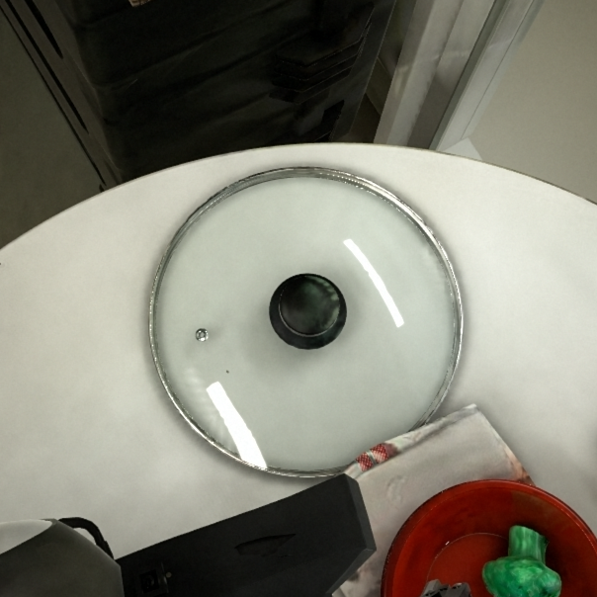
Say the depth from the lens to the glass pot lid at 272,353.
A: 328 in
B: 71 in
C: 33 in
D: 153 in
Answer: C
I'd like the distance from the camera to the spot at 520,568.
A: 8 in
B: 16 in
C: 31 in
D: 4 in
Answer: C
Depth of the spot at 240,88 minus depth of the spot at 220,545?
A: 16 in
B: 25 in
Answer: B
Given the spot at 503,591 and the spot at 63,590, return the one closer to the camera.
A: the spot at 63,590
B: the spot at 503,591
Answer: A
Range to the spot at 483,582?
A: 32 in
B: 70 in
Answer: A
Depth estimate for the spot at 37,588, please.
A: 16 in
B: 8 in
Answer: A
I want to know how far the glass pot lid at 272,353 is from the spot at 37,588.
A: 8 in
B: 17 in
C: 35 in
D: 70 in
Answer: B
